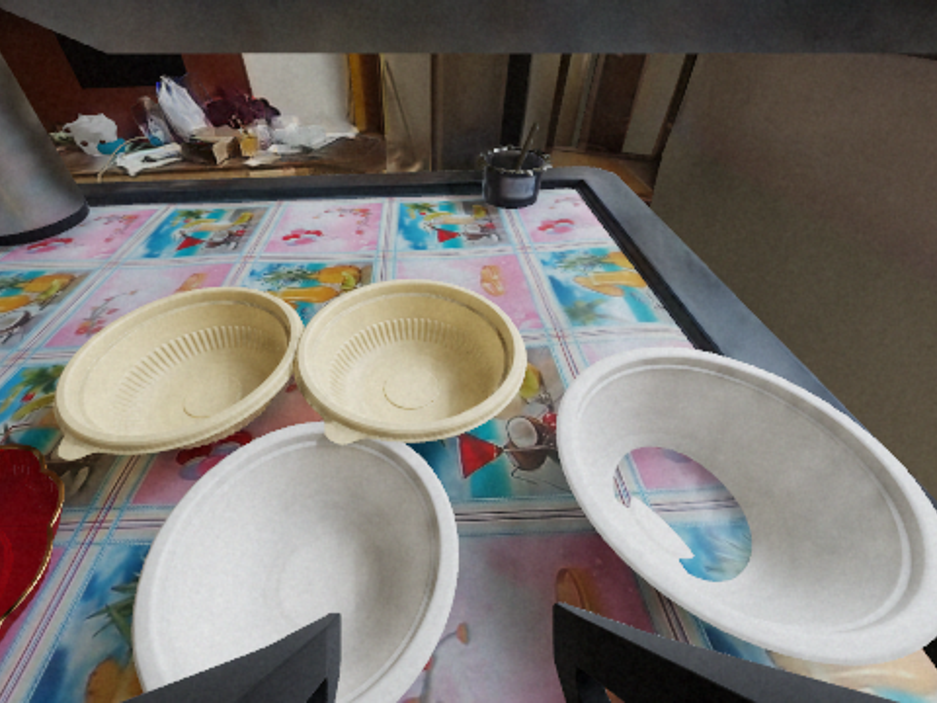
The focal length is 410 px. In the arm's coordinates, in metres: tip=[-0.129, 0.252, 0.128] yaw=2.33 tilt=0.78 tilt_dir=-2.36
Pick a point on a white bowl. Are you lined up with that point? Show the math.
White bowl: pixel (809, 498)
Spot straight below the gripper: (442, 698)
Error right in the picture ≈ 0.193 m
Error up in the picture ≈ 0.076 m
Picture right, in the arm's axes = (cos(yaw), sin(yaw)) = (cos(2.33), sin(2.33)) = (-0.688, 0.725)
Picture up, in the arm's axes = (-sin(yaw), cos(yaw)) = (-0.725, -0.688)
Move = error right · picture right + error up · picture up = 0.193 · (-0.688, 0.725) + 0.076 · (-0.725, -0.688) = (-0.188, 0.088) m
New position = tip + move = (-0.129, 0.252) + (-0.188, 0.088) = (-0.317, 0.340) m
Length of the move = √((-0.188)² + 0.088²) = 0.208 m
Lined up (within 0.02 m)? 0.208 ≥ 0.02, so no
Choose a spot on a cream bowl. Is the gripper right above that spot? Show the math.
Cream bowl: pixel (145, 373)
Spot straight below the gripper: (442, 698)
Error right in the picture ≈ -0.214 m
Error up in the picture ≈ 0.184 m
Picture right, in the arm's axes = (cos(yaw), sin(yaw)) = (cos(2.33), sin(2.33)) = (-0.688, 0.725)
Picture up, in the arm's axes = (-sin(yaw), cos(yaw)) = (-0.725, -0.688)
Move = error right · picture right + error up · picture up = -0.214 · (-0.688, 0.725) + 0.184 · (-0.725, -0.688) = (0.014, -0.282) m
New position = tip + move = (-0.129, 0.252) + (0.014, -0.282) = (-0.115, -0.030) m
Length of the move = √(0.014² + (-0.282)²) = 0.282 m
Lined up (within 0.02 m)? 0.282 ≥ 0.02, so no
